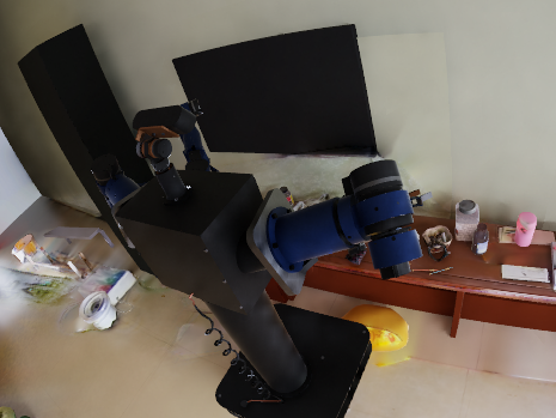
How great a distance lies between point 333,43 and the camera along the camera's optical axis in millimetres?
1172

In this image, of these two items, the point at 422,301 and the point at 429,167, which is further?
the point at 422,301

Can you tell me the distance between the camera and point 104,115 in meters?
1.795

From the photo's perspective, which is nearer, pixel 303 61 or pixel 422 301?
pixel 303 61

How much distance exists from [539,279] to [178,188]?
1.243 metres

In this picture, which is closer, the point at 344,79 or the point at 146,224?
the point at 146,224

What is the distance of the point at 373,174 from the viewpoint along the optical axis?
21.31 inches

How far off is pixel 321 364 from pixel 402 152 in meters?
0.902

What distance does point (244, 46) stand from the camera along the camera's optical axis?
4.459 ft

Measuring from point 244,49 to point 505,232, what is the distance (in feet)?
4.359

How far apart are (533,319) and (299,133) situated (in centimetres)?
141.8

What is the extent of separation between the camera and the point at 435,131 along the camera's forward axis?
4.066ft

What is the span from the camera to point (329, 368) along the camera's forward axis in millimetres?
1212

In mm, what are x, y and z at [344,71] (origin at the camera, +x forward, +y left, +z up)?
(1225, -245, 510)

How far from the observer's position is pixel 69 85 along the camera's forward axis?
157.8cm

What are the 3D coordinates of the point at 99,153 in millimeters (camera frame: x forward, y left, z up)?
(1808, 1009, 304)

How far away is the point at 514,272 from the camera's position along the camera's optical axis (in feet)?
3.598
